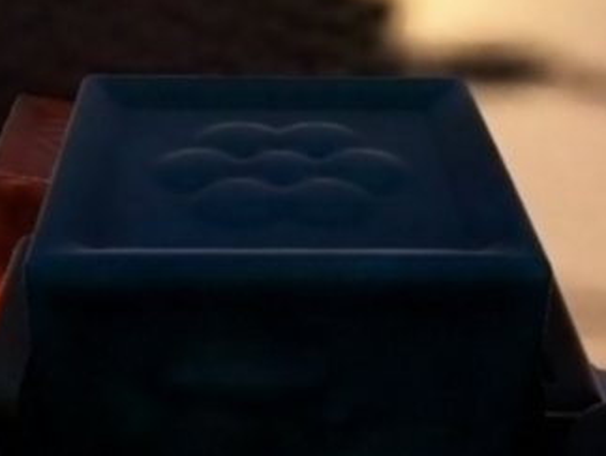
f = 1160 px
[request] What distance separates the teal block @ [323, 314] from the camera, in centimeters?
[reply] The depth is 12.1 centimeters.
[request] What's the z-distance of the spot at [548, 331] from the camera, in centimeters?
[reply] It's 12.7 centimeters away.
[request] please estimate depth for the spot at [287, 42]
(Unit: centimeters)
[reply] About 30.7 centimeters.
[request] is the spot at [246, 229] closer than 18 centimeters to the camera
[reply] Yes
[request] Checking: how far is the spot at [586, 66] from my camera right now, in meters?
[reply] 0.314 meters from the camera.
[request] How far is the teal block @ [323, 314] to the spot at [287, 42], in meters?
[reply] About 0.195 meters apart.
